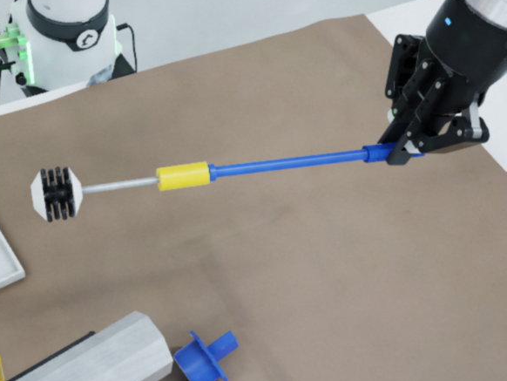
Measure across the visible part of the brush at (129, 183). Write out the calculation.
True size ≈ 15.5 cm
Endpoints: (32, 197), (209, 172)
Apparent size = sqrt((209 - 32)^2 + (197 - 172)^2) = 179 px
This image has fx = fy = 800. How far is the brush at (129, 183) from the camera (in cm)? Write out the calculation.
Distance from the camera = focal length * true size / apparent size = 800 * 15.5 / 179 = 69.3 cm
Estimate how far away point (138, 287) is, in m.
0.931
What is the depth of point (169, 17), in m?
1.921
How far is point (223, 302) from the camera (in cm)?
92.5
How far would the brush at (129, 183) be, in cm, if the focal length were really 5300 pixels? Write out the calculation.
Distance from the camera = focal length * true size / apparent size = 5300 * 15.5 / 179 = 458.9 cm
